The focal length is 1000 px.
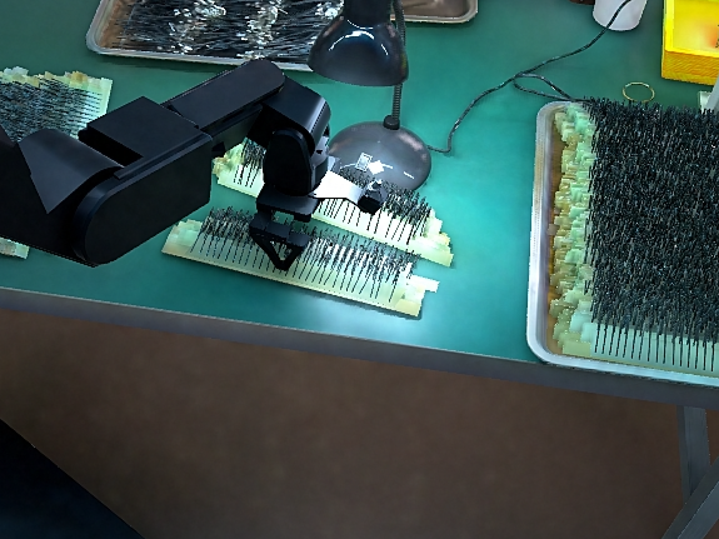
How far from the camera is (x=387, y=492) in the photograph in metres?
1.841

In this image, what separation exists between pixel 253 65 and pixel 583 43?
0.654m

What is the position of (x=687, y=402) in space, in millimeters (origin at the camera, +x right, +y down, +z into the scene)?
(373, 151, 1150)

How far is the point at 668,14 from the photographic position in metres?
1.461

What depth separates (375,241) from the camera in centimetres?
124.6

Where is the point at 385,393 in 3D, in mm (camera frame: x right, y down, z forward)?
(52, 244, 1971)

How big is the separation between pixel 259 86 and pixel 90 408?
1.085 m

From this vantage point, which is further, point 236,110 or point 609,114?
point 609,114

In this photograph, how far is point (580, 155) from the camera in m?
1.311

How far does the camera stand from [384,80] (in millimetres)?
1072

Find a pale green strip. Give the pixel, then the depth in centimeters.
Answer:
(387, 299), 118.1 centimeters

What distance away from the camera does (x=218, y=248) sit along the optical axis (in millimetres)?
1215

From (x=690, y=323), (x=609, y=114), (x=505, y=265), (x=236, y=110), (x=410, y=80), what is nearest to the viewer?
(x=236, y=110)

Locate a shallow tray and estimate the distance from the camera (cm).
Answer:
(542, 201), 127.2 cm

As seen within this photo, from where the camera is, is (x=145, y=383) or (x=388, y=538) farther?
(x=145, y=383)

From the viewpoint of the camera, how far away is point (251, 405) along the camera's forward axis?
194.0 centimetres

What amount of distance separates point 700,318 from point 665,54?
44.6 cm

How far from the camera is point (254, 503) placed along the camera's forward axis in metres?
1.815

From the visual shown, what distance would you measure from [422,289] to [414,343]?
7.7cm
